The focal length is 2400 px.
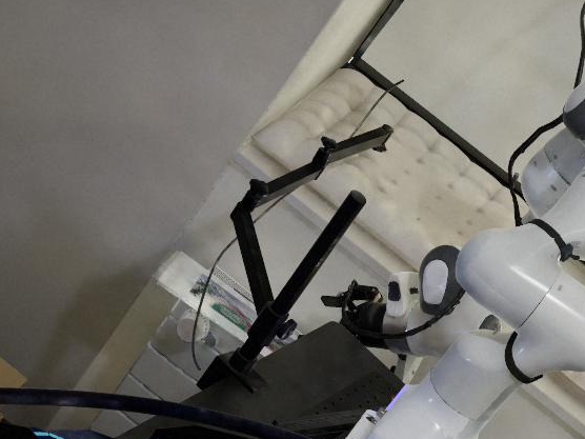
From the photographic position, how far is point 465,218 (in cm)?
418.5

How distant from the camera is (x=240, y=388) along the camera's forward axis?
137.48 inches

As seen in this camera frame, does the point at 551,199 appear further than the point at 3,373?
Yes

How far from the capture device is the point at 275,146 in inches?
159.17

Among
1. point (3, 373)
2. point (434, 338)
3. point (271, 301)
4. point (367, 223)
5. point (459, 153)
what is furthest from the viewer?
point (459, 153)

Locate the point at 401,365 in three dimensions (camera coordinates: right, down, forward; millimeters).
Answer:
(175, 235, 3849)

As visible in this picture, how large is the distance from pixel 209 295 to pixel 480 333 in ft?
2.376

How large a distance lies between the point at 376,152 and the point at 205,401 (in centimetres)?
87.9

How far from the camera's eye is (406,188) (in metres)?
4.144

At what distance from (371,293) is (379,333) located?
0.245 metres

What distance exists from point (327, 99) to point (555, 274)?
0.968 meters

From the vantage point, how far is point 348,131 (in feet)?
13.648

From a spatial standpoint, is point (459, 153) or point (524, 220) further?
point (459, 153)

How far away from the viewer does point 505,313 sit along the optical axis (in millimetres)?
3347

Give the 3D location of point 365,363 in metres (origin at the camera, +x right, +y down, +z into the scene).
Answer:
(0.114, 0.225, 3.736)

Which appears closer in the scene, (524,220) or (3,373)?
(3,373)

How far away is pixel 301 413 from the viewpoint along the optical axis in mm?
3532

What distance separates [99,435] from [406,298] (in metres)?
0.773

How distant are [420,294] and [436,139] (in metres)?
0.629

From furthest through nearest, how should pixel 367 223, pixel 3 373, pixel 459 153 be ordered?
pixel 459 153
pixel 367 223
pixel 3 373

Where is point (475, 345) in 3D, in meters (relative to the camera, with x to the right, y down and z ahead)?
(0.260, 0.180, 3.403)

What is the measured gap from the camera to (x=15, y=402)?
10.045ft

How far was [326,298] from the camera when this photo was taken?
12.942 feet
